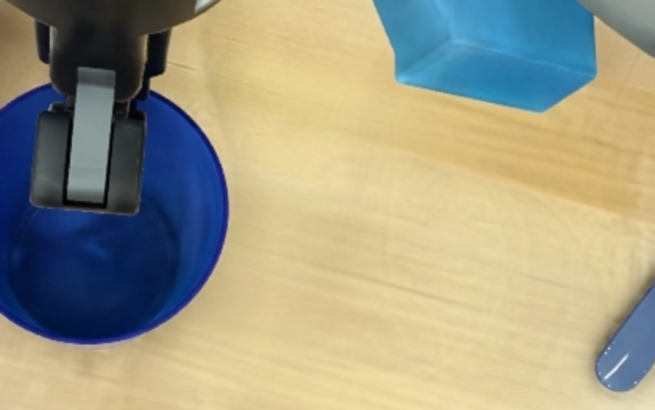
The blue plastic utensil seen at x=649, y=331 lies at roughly 0.569 m from the camera.
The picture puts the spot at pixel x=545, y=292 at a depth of 0.571 m.
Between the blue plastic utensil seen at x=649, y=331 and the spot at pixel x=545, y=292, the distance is 0.042 m.
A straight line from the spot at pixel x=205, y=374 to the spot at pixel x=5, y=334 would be 0.076 m long.
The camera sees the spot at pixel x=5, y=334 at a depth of 0.539 m.
